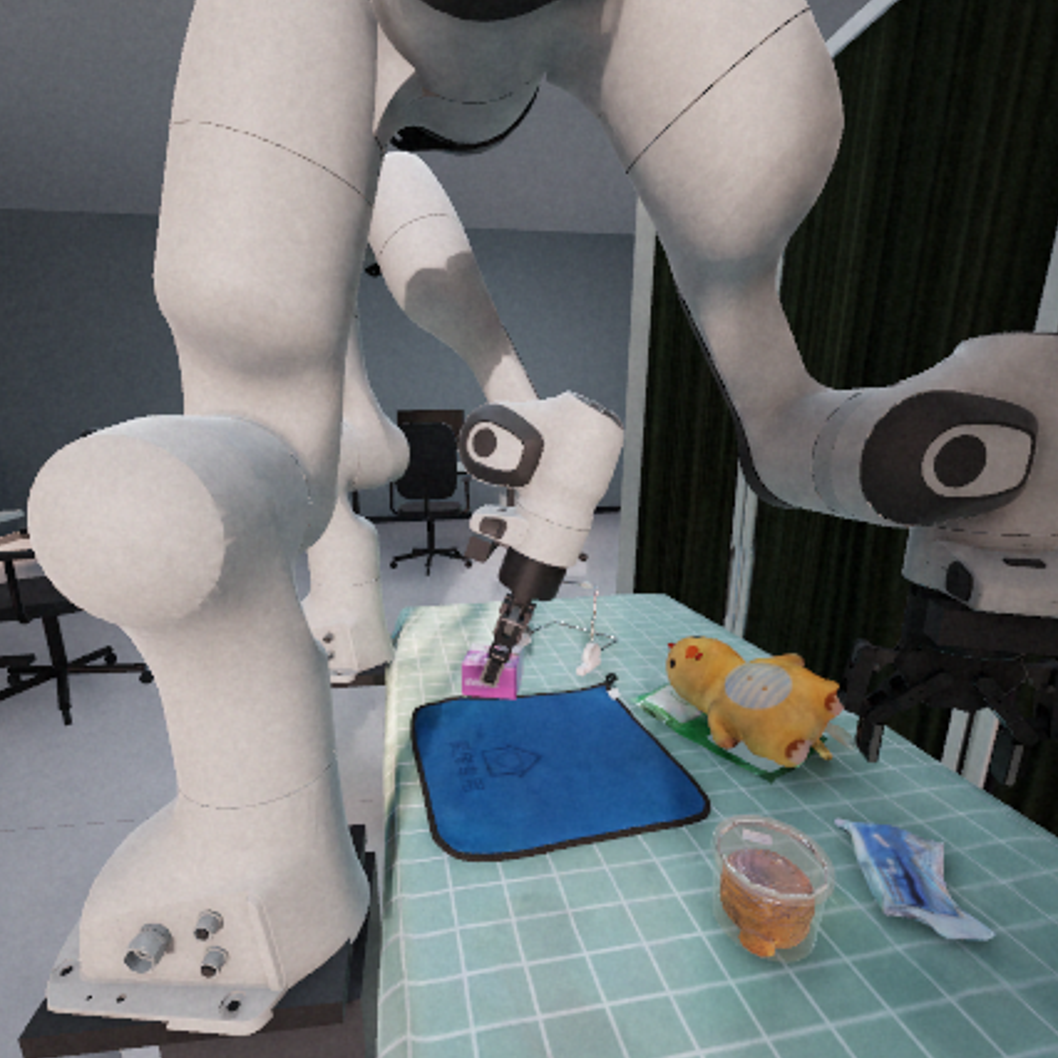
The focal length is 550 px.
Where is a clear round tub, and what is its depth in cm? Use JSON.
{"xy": [776, 942], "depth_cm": 40.6}
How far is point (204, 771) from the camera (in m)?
0.355
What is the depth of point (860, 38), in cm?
96.4
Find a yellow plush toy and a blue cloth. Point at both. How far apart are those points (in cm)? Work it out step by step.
Yellow plush toy: pixel (773, 721), depth ≈ 61.2 cm
Blue cloth: pixel (470, 743), depth ≈ 68.6 cm
Gap in the image plane ≈ 34.1 cm
Depth gap = 68.6 - 61.2 = 7.4 cm
Distance = √(gap in the image plane² + depth gap²) = √(34.1² + 7.4²) = 34.9 cm
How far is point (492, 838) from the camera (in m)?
0.529
